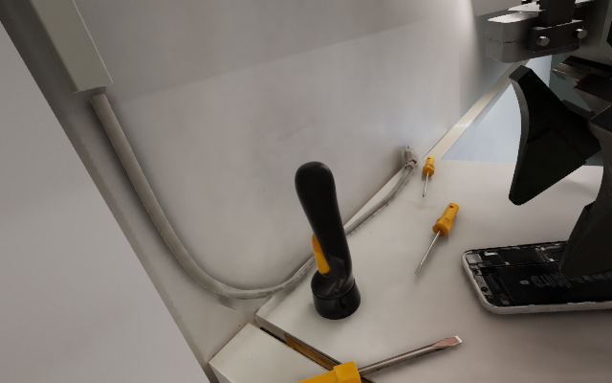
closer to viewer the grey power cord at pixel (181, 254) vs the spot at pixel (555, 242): The grey power cord at pixel (181, 254)
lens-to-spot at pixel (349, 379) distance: 21.0 centimetres
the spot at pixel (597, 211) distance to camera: 18.2 centimetres
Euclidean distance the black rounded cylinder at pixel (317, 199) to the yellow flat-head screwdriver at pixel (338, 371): 12.3 centimetres
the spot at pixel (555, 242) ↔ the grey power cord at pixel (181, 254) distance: 33.5 centimetres
